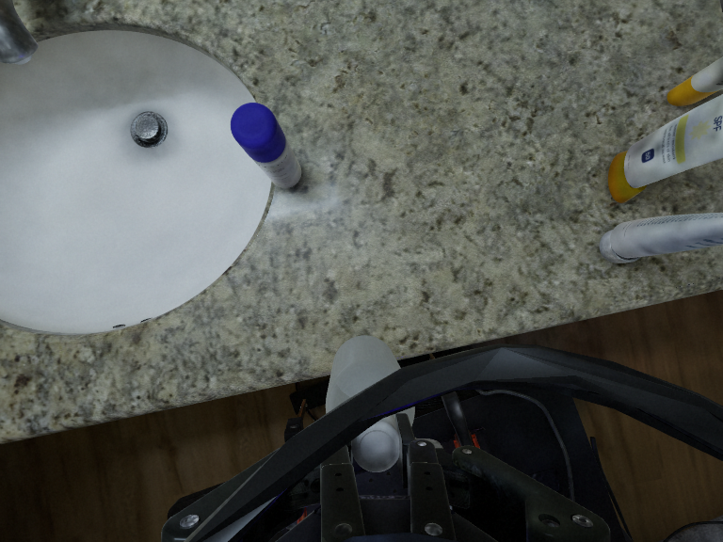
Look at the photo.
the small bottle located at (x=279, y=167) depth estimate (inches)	12.3
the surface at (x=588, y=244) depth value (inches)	14.7
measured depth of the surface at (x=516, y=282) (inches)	14.7
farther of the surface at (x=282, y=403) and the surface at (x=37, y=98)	surface at (x=282, y=403)
